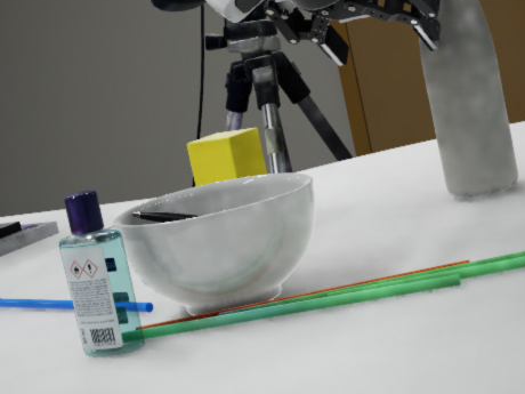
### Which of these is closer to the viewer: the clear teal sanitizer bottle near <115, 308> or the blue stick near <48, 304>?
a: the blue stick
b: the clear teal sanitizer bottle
b

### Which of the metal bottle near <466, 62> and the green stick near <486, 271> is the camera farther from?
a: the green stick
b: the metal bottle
b

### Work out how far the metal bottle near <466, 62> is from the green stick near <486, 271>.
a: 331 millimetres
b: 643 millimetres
a

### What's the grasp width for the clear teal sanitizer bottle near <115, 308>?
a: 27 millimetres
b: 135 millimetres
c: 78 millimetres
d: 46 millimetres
d

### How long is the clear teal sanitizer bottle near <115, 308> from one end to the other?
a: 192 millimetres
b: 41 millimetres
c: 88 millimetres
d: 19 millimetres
c

